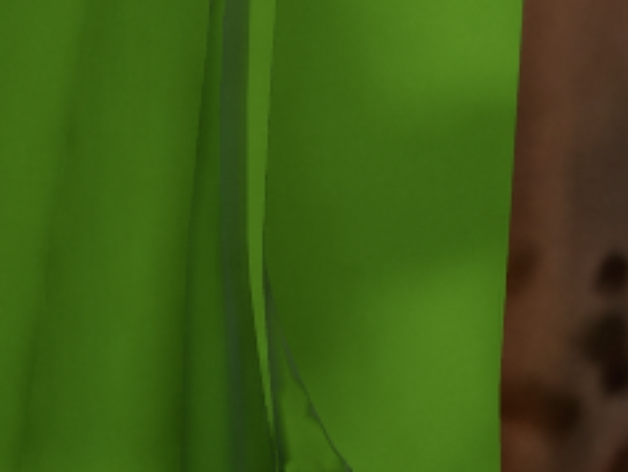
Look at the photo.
**Question:** Can you tell me which is farther away, the spot at pixel (250,433) or the spot at pixel (390,430)?
**Answer:** The spot at pixel (390,430) is further away.

**Question:** How far into the scene is the spot at pixel (157,327), counting from the camera?
**Answer:** Roughly 217 millimeters.

**Question:** For this image, determine the depth of the spot at pixel (443,428).
**Answer:** The spot at pixel (443,428) sits about 253 millimeters away.

**Question:** Is the gap between the camera and the spot at pixel (366,377) smaller than 200 millimeters? Reply YES or NO.
**Answer:** NO

